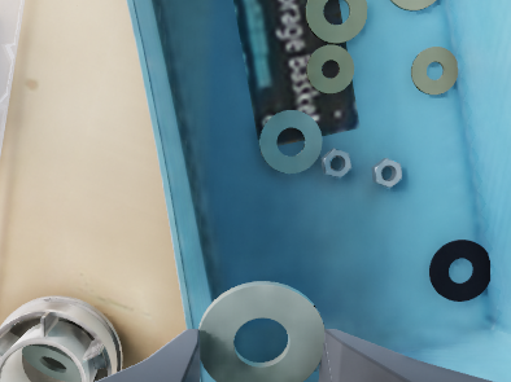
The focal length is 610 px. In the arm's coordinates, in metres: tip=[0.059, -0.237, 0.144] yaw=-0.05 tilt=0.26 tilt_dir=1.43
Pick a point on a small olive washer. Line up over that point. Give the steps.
Small olive washer: pixel (322, 80)
Spot straight below the gripper: (226, 268)
Offset right in the image: about 0.035 m
Offset up in the image: about 0.071 m
Image right, in the arm's axes = (cos(yaw), sin(yaw)) = (cos(-0.05), sin(-0.05)) = (0.999, -0.050)
Image up, in the arm's axes = (-sin(yaw), cos(yaw)) = (0.050, 0.999)
Move = offset right * image right + offset up * image up = 0.035 * (0.999, -0.050) + 0.071 * (0.050, 0.999) = (0.039, 0.069) m
New position = tip + move = (0.059, -0.237) + (0.039, 0.069) = (0.098, -0.168) m
Distance to move = sqrt(0.039^2 + 0.069^2) = 0.079 m
Lined up already (within 0.02 m)? 0.079 >= 0.02, so no
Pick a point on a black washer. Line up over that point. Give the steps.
Black washer: pixel (480, 263)
Spot straight below the gripper: (226, 268)
Offset right in the image: about 0.098 m
Offset up in the image: about 0.002 m
Image right, in the arm's axes = (cos(yaw), sin(yaw)) = (cos(-0.05), sin(-0.05)) = (0.999, -0.050)
Image up, in the arm's axes = (-sin(yaw), cos(yaw)) = (0.050, 0.999)
Move = offset right * image right + offset up * image up = 0.098 * (0.999, -0.050) + 0.002 * (0.050, 0.999) = (0.098, -0.003) m
New position = tip + move = (0.059, -0.237) + (0.098, -0.003) = (0.157, -0.240) m
Distance to move = sqrt(0.098^2 + (-0.003)^2) = 0.098 m
Lined up already (within 0.02 m)? 0.098 >= 0.02, so no
